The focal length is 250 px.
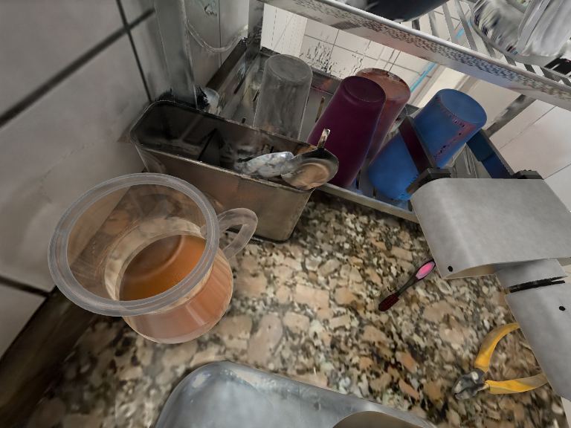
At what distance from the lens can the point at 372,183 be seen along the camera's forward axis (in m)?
0.389

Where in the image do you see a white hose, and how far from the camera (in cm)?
(189, 27), 28.0 cm

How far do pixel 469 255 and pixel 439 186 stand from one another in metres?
0.069

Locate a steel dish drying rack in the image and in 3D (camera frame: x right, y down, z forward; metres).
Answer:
[357,18], at (0.052, -0.140, 0.175)

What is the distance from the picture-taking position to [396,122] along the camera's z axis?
0.439 meters

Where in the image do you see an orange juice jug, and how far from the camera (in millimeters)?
[119, 227], 170 millimeters

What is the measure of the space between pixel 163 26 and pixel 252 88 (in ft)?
0.836

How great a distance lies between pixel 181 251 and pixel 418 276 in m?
0.308

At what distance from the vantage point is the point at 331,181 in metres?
0.351

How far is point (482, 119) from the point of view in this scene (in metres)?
0.281

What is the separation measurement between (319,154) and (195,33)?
27.7 cm

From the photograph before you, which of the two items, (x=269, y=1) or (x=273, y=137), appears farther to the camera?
(x=273, y=137)

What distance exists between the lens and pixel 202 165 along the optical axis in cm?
22.0

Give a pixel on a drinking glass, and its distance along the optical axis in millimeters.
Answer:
(271, 108), 308 millimeters

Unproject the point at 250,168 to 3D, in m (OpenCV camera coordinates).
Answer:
(-0.029, -0.038, 0.202)

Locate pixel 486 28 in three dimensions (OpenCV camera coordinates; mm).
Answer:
(212, -195, 258)

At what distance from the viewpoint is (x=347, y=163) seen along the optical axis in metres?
0.324

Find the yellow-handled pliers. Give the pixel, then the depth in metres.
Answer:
(470, 382), 0.286 metres

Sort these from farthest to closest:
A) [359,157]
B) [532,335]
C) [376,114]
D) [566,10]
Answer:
1. [359,157]
2. [376,114]
3. [532,335]
4. [566,10]

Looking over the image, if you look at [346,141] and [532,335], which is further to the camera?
[346,141]

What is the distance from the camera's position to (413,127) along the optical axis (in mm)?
292

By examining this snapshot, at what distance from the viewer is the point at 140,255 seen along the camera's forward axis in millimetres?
239
